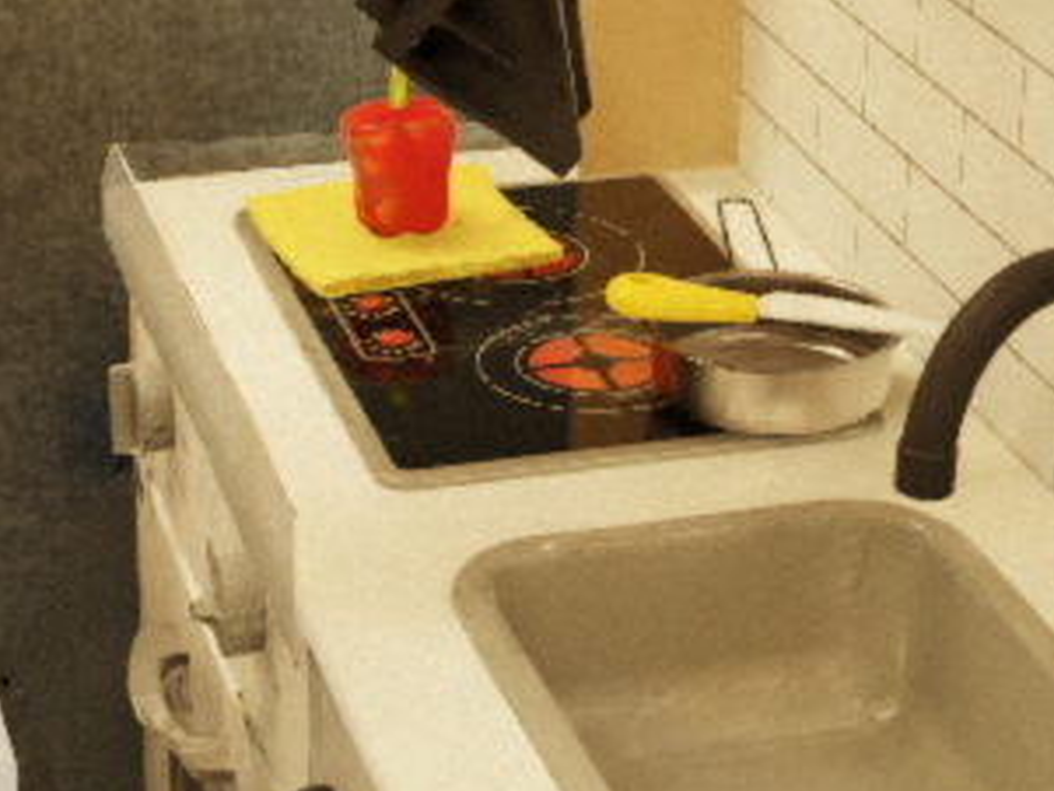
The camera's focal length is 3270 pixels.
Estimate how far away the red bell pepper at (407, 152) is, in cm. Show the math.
True size ~ 4.4 cm
Edge pixels: (346, 152), (455, 152)
Size in the image = 455 - 346 = 109 px
Depth = focal length * true size / size in the image = 3270 * 4.4 / 109 = 132.0 cm
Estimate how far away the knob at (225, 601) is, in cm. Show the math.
True size ~ 3.8 cm
Edge pixels: (225, 553), (225, 657)
Size in the image = 657 - 553 = 104 px
Depth = focal length * true size / size in the image = 3270 * 3.8 / 104 = 119.5 cm
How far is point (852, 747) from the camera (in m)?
1.13
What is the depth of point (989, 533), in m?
1.14
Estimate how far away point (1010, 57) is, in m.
1.18
